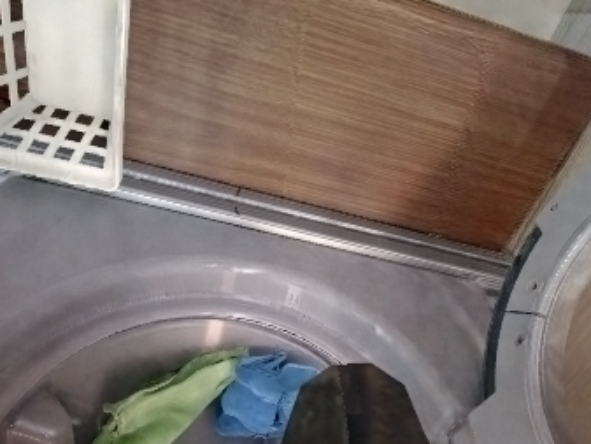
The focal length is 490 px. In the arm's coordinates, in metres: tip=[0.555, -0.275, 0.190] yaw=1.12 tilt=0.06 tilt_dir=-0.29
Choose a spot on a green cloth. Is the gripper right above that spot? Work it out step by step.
Green cloth: pixel (185, 399)
Spot straight below the gripper: (329, 47)
Error right in the image ≈ -0.094 m
Error up in the image ≈ -0.181 m
Image right, in the arm's axes = (cos(yaw), sin(yaw)) = (cos(1.12), sin(1.12)) = (0.436, 0.900)
Image up, in the arm's axes = (-sin(yaw), cos(yaw)) = (-0.900, 0.436)
Move = error right × image right + error up × image up = -0.094 × (0.436, 0.900) + (-0.181) × (-0.900, 0.436) = (0.122, -0.164) m
New position = tip + move = (0.555, -0.275) + (0.122, -0.164) = (0.677, -0.439) m
Distance to move = √(0.122² + (-0.164)²) = 0.204 m
Lined up (within 0.02 m)? 0.204 ≥ 0.02, so no
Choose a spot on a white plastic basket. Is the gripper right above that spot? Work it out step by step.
White plastic basket: pixel (64, 4)
Spot straight below the gripper: (329, 47)
Error right in the image ≈ -0.171 m
Error up in the image ≈ 0.027 m
Image right, in the arm's axes = (cos(yaw), sin(yaw)) = (cos(1.12), sin(1.12)) = (0.436, 0.900)
Image up, in the arm's axes = (-sin(yaw), cos(yaw)) = (-0.900, 0.436)
Move = error right × image right + error up × image up = -0.171 × (0.436, 0.900) + 0.027 × (-0.900, 0.436) = (-0.099, -0.142) m
New position = tip + move = (0.555, -0.275) + (-0.099, -0.142) = (0.456, -0.417) m
Distance to move = √((-0.099)² + (-0.142)²) = 0.173 m
Lined up (within 0.02 m)? 0.173 ≥ 0.02, so no
